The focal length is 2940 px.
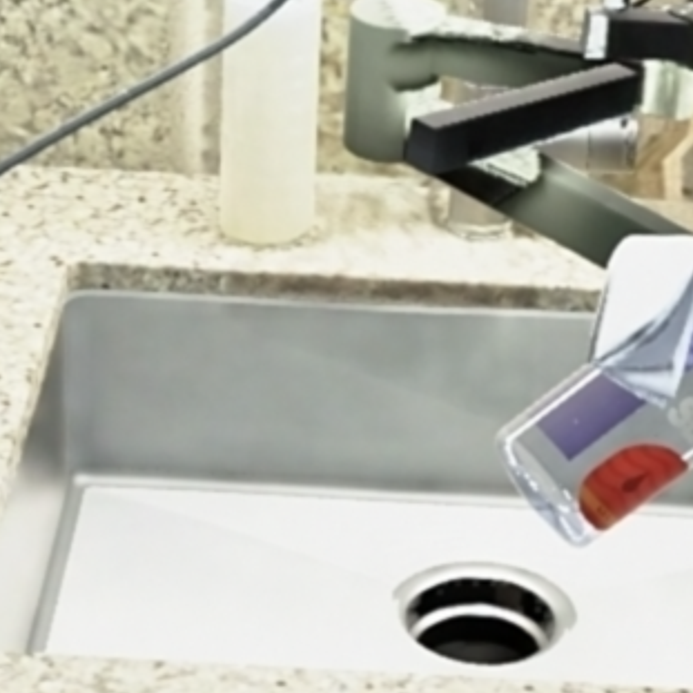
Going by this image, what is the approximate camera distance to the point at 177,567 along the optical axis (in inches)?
69.64

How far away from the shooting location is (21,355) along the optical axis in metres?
1.676

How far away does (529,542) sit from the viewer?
71.05 inches

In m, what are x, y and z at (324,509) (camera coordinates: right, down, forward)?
(-0.014, 0.100, 1.825)

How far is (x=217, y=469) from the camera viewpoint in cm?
183.7

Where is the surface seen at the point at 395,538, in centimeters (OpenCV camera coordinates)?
(3.0, 11.7, 180.5)

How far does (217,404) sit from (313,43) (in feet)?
0.772

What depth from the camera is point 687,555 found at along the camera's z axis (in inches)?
70.76

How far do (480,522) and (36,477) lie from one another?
293mm

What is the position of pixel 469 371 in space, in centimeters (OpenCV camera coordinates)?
(7.5, 1.5, 179.3)

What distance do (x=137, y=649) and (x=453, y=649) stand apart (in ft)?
0.687

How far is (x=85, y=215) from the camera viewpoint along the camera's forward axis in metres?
1.825

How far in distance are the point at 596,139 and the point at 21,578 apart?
43.8cm

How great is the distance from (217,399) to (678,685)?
336 millimetres

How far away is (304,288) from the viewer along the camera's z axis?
1780mm

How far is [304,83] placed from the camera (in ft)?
5.727

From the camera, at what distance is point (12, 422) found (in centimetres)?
161.4
